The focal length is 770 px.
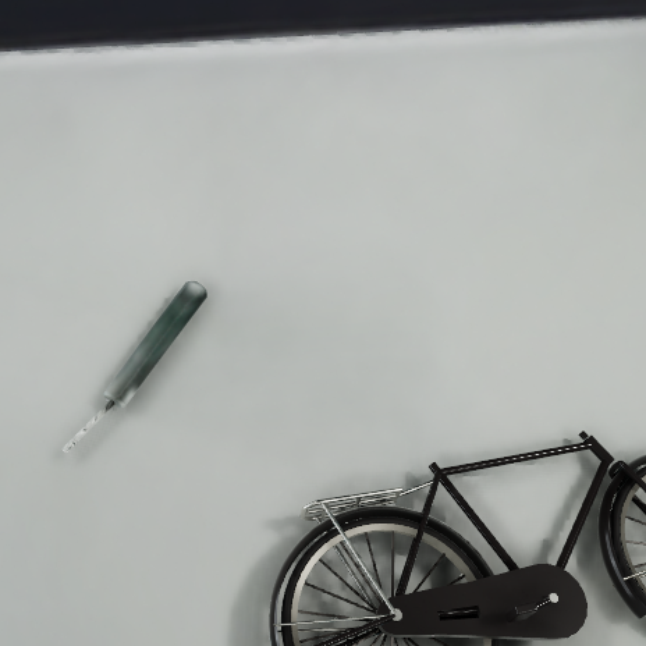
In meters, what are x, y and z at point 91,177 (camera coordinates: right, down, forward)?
(-0.100, -0.063, 0.334)

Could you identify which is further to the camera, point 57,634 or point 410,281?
point 410,281

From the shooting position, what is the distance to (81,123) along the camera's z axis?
352 mm

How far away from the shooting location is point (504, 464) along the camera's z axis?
10.37 inches

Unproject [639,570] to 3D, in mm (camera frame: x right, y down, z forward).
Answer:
(106, 83, 255)

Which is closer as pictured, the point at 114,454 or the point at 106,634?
the point at 106,634

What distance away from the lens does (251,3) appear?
0.371 m

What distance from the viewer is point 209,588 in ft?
0.792

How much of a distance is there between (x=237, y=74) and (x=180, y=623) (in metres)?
0.257

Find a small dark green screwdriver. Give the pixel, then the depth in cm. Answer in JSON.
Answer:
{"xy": [173, 322], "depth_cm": 28.5}

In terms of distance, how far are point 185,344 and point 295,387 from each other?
0.046m

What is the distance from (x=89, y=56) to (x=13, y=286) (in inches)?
5.41

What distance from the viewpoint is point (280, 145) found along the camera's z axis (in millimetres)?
353

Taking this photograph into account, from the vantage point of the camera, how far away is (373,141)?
35.8 centimetres

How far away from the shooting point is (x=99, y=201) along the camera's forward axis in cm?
32.7

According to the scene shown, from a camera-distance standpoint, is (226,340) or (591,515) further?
(226,340)

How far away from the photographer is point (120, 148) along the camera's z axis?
34.5cm

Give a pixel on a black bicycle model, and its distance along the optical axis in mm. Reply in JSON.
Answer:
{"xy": [493, 614], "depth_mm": 226}

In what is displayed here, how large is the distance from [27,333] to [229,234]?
0.294 ft
